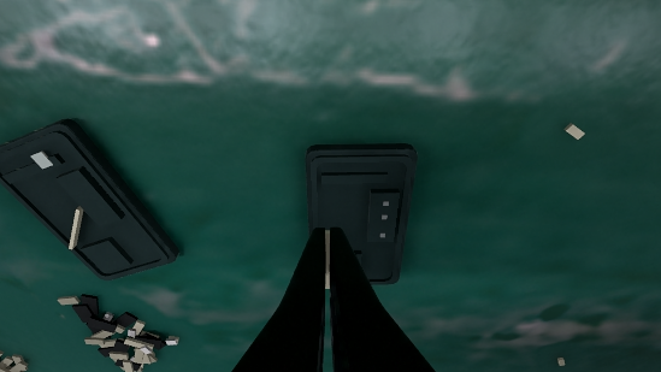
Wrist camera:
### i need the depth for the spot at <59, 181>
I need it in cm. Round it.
The camera is 12cm from the spot at <59, 181>.

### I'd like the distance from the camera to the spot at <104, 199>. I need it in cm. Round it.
Looks like 12cm.

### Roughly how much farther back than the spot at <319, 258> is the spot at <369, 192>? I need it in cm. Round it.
5cm more distance.

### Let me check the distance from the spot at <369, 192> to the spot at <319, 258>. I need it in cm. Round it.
My estimate is 5cm.

